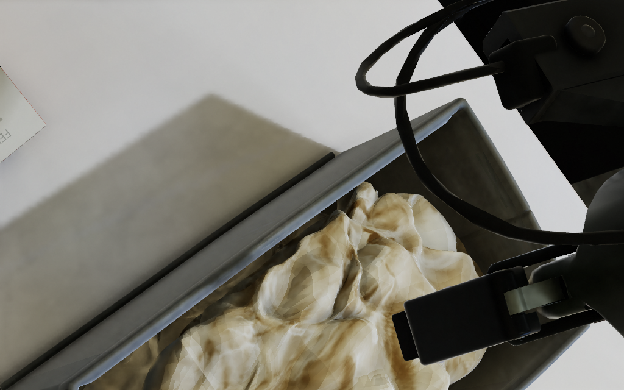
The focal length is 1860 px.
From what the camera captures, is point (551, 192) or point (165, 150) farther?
point (551, 192)

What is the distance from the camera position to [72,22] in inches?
41.15

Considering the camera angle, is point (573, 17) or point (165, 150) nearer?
point (573, 17)

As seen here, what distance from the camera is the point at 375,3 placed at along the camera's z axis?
1151mm

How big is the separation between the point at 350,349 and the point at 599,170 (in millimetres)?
695

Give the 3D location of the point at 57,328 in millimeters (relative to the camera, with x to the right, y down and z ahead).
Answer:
(-137, 72, 1004)

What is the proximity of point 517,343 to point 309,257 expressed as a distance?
212 mm

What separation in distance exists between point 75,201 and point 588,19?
0.43m

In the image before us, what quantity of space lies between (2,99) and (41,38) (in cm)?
7.7

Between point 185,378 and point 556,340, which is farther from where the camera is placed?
point 556,340

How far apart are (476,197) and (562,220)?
6.55 inches

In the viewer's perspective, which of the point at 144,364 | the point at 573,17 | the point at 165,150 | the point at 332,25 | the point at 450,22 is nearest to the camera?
the point at 573,17

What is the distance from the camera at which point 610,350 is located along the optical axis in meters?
1.19

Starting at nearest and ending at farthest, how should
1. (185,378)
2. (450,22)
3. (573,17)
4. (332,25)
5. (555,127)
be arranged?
1. (573,17)
2. (450,22)
3. (185,378)
4. (332,25)
5. (555,127)

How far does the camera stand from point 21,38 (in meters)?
1.03

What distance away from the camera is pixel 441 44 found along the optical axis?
46.04 inches

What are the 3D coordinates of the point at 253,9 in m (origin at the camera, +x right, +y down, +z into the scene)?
(-0.035, -0.111, 1.106)

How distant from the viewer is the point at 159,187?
105.1cm

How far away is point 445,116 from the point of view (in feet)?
3.27

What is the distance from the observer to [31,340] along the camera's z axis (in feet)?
3.26

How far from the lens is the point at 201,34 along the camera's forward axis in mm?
1085

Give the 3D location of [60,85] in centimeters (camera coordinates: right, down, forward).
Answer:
(-14.0, -6.1, 103.4)

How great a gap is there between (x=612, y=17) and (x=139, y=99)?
42.7 cm
